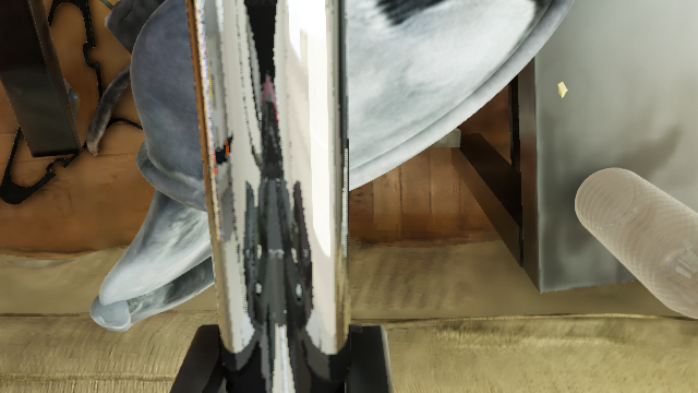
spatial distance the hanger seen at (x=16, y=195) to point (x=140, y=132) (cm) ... 25.3
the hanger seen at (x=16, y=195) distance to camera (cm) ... 97.2
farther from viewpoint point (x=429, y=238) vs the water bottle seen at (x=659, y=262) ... point (x=429, y=238)
